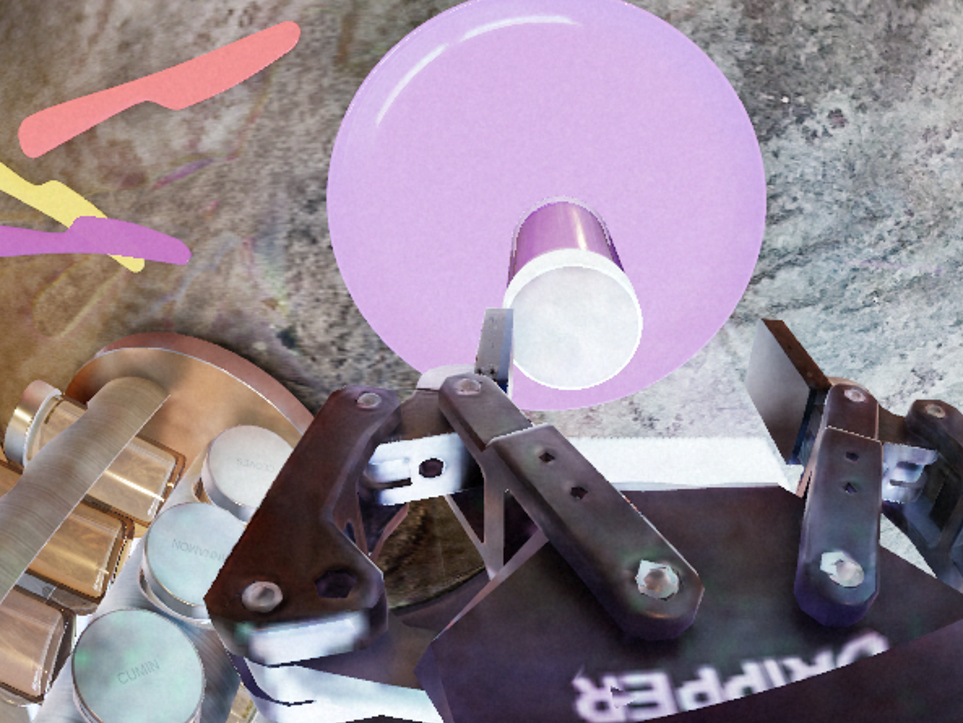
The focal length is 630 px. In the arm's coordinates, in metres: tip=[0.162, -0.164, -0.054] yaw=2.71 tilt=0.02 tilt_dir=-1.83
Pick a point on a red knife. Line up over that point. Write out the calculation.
Red knife: pixel (226, 69)
Spot straight below the gripper: (620, 302)
Offset right in the picture ~ -0.167 m
Offset up in the picture ~ 0.068 m
Picture right, in the arm's axes = (cos(yaw), sin(yaw)) = (cos(2.71), sin(2.71)) = (-0.908, 0.418)
Picture up, in the arm's axes = (-sin(yaw), cos(yaw)) = (-0.418, -0.908)
Move = offset right * picture right + offset up * picture up = -0.167 * (-0.908, 0.418) + 0.068 * (-0.418, -0.908) = (0.123, -0.132) m
Goal = tip + move = (0.162, -0.164) + (0.123, -0.132) = (0.285, -0.296) m
Length of the move = sqrt(0.123**2 + (-0.132)**2) = 0.180 m
Lined up to begin with (within 0.02 m)? 0.180 >= 0.02, so no
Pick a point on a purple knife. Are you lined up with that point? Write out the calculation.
Purple knife: pixel (82, 239)
Spot straight below the gripper: (620, 302)
Offset right in the picture ~ -0.262 m
Offset up in the picture ~ -0.009 m (as if seen from straight overhead; perspective puts the point's pixel above the landing spot)
Picture right, in the arm's axes = (cos(yaw), sin(yaw)) = (cos(2.71), sin(2.71)) = (-0.908, 0.418)
Picture up, in the arm's axes = (-sin(yaw), cos(yaw)) = (-0.418, -0.908)
Move = offset right * picture right + offset up * picture up = -0.262 * (-0.908, 0.418) + (-0.009) * (-0.418, -0.908) = (0.242, -0.101) m
Goal = tip + move = (0.162, -0.164) + (0.242, -0.101) = (0.404, -0.265) m
Length of the move = sqrt(0.242**2 + (-0.101)**2) = 0.262 m
Lined up (within 0.02 m)? 0.262 >= 0.02, so no
